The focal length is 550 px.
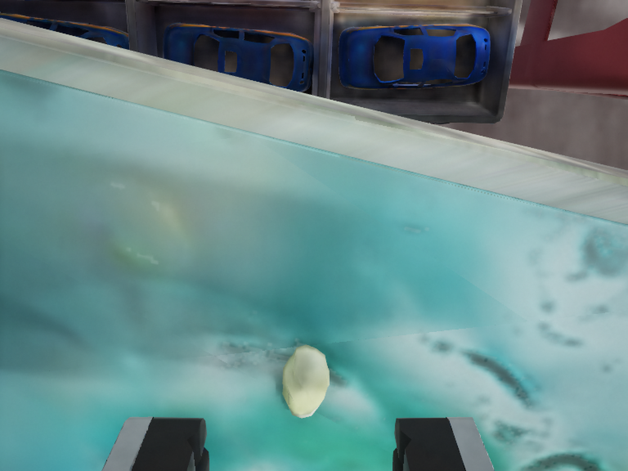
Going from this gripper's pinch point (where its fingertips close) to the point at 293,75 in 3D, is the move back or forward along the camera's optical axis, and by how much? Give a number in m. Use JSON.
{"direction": "forward", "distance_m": 0.345}

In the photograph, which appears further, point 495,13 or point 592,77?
point 592,77

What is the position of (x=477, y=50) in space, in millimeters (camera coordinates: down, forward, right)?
(-153, 450, 135)

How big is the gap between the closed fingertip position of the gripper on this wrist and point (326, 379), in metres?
0.020

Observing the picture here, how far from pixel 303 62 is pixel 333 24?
0.047 metres

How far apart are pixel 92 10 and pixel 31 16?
0.053 m

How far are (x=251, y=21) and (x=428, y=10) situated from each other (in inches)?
5.83

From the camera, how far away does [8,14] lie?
1.471 ft

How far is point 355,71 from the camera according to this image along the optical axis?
0.463 meters

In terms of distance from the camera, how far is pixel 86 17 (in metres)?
0.465

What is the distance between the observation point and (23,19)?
0.445m

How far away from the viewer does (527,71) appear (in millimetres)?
600

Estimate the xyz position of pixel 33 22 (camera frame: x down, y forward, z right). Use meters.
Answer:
(-0.182, 0.466, -0.240)

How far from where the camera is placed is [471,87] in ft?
1.601

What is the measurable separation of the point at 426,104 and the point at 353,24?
93 millimetres

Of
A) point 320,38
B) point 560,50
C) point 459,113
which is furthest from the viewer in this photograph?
point 560,50

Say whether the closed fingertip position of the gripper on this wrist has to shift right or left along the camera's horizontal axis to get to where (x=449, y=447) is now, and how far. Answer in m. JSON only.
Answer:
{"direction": "right", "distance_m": 0.027}

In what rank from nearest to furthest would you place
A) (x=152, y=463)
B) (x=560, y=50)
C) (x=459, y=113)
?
(x=152, y=463), (x=459, y=113), (x=560, y=50)

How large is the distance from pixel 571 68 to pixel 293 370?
0.503 meters

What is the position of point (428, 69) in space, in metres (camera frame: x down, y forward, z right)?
(-0.135, 0.444, 0.093)

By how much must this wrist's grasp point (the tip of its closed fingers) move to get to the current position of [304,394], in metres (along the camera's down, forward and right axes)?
(-0.003, 0.019, 0.000)

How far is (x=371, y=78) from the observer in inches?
18.22

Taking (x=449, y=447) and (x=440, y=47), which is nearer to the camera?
(x=449, y=447)

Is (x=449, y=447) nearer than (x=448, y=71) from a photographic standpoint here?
Yes

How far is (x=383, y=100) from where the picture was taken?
49.0 cm

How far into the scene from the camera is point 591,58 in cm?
49.0
